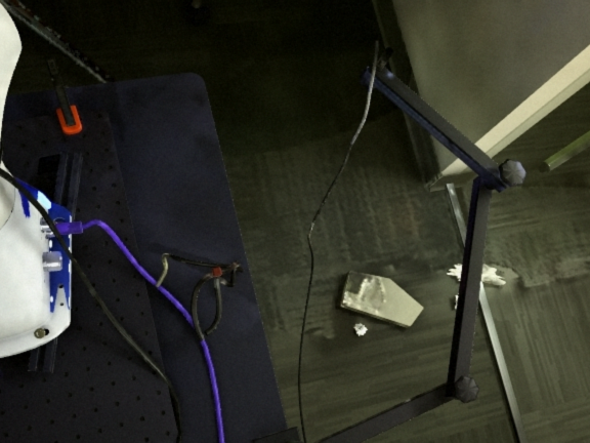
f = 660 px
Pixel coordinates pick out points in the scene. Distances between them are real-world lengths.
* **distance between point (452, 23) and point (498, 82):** 0.24 metres
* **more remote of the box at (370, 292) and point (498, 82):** the box at (370, 292)
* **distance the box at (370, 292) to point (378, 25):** 0.82 metres
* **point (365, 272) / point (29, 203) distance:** 1.12 metres
